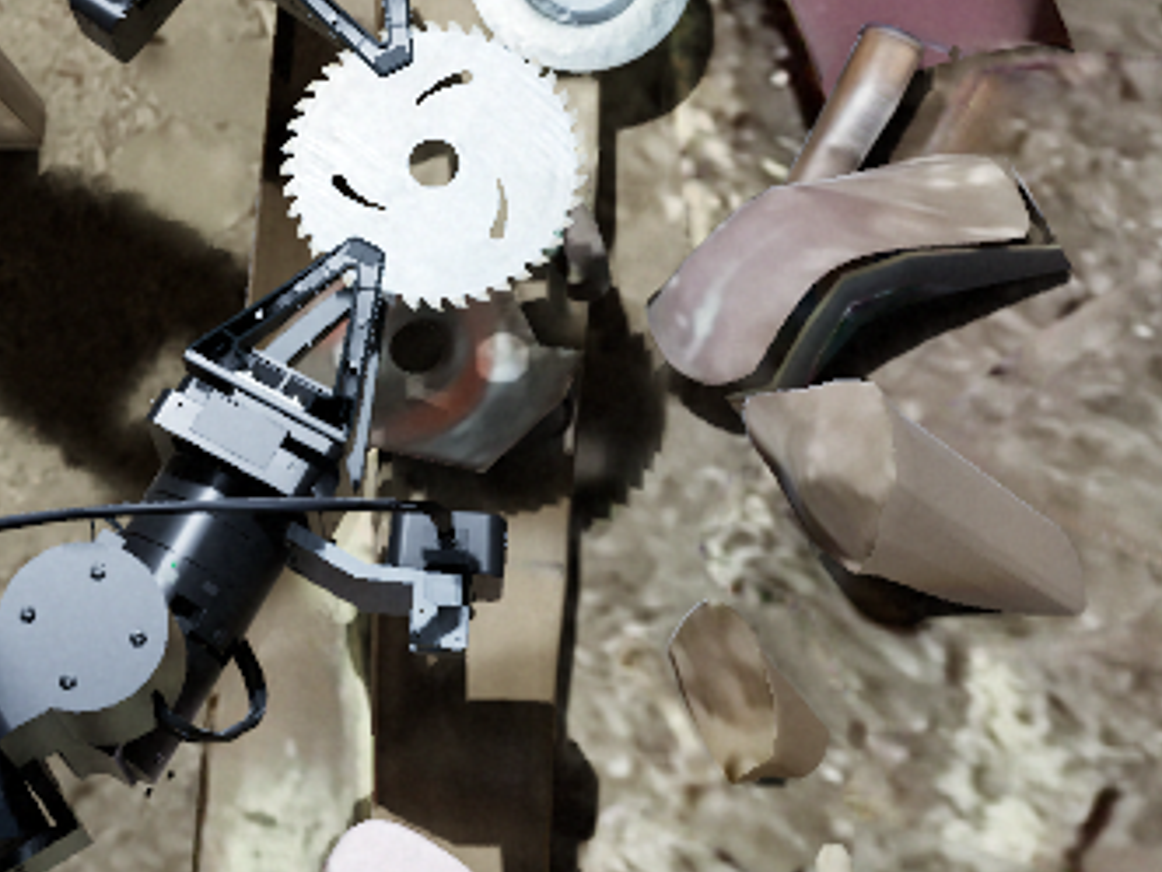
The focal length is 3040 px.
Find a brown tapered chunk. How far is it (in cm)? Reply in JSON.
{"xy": [869, 509], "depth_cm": 116.9}
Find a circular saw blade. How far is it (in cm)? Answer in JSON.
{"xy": [446, 229], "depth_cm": 113.0}
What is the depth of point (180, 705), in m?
1.064
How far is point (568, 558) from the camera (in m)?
1.209
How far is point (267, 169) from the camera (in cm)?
145.0
